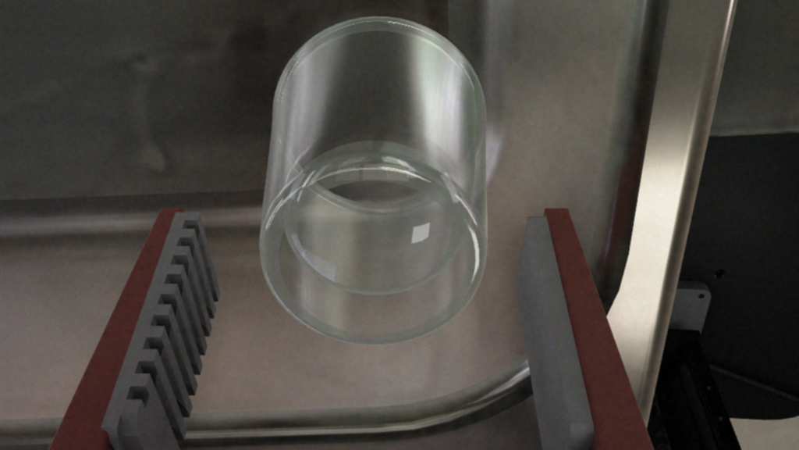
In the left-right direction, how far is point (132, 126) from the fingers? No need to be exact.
6 cm to the left
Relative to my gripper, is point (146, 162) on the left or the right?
left
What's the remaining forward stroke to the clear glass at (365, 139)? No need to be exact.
1 cm
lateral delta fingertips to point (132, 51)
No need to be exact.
6 cm to the left
